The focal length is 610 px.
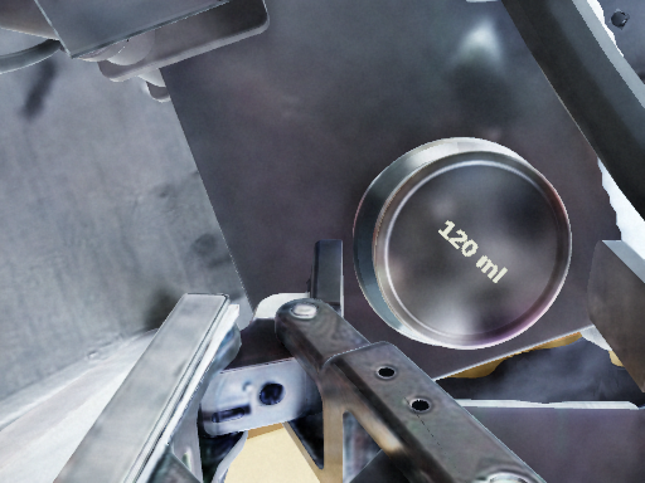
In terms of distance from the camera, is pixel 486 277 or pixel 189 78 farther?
pixel 189 78

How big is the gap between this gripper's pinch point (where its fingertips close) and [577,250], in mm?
74

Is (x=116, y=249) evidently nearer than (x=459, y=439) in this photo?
No

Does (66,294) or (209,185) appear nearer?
(209,185)

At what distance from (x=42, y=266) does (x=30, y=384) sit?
225 mm

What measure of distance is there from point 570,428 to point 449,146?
9.5 centimetres

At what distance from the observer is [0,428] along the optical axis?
1155 millimetres

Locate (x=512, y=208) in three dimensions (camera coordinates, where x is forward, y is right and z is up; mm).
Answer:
(149, 46, 8)

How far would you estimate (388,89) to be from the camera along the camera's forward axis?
0.724 feet

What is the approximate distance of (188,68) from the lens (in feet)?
0.734

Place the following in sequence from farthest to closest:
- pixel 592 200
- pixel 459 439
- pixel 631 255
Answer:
pixel 592 200
pixel 631 255
pixel 459 439

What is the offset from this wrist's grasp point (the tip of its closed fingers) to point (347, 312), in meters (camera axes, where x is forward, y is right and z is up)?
(0.058, -0.030, -0.021)

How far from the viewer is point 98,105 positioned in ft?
3.593

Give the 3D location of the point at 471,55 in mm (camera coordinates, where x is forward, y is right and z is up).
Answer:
(218, 53, 66)

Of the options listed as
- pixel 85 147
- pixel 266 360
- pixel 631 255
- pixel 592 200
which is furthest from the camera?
pixel 85 147

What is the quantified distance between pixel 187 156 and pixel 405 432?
1059 millimetres

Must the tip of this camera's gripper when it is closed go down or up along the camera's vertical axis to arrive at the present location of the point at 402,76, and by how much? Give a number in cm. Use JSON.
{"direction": "up", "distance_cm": 6.5}

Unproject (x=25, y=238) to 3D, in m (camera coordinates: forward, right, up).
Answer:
(1.122, -0.543, 0.006)

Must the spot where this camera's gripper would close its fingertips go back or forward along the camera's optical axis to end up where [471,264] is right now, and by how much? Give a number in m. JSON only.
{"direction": "back", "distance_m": 0.020}

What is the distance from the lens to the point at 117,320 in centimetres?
112.5

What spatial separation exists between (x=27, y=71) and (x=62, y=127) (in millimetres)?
118

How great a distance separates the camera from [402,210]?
0.492 feet

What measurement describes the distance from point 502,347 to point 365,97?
10.5 centimetres

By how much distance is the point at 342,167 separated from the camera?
8.81 inches

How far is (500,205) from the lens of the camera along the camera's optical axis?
149 mm

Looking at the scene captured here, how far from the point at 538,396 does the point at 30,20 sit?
0.302 m

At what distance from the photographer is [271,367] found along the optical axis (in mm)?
117
